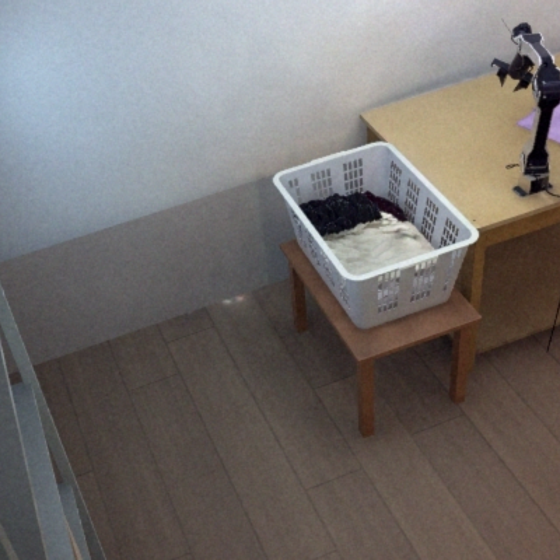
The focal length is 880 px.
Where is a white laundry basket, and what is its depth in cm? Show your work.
Pixel: (374, 181)
Endpoints: (308, 258), (449, 202)
Span in pixels = sqrt((449 - 308)^2 + (258 - 202)^2) = 152 px
Real span ≈ 49.4 cm
Depth = focal length * real span / span in pixels = 880 * 49.4 / 152 = 286.0 cm
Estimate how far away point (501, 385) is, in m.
3.01
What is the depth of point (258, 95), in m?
3.00
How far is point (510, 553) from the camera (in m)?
2.54
